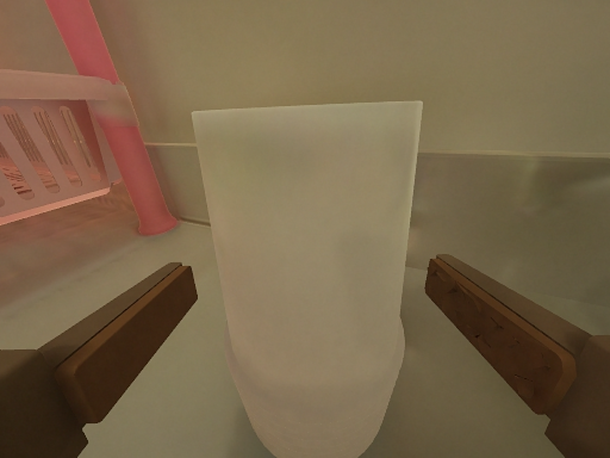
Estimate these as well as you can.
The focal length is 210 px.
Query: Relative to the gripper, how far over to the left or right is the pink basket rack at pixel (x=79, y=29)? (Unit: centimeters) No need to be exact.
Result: left: 17
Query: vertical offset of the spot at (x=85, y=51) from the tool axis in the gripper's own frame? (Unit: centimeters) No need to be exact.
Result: up: 12
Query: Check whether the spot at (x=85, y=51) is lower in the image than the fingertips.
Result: no
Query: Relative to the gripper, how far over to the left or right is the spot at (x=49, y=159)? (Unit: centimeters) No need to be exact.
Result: left: 20
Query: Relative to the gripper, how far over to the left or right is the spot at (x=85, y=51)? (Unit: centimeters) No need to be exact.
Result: left: 18
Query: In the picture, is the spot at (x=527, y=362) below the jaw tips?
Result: yes
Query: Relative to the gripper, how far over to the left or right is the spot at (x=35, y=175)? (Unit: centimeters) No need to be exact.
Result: left: 21
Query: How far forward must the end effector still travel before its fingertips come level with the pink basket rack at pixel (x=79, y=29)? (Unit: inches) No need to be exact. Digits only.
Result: 6
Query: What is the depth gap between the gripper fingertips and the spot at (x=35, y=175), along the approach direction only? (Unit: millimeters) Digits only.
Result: 109
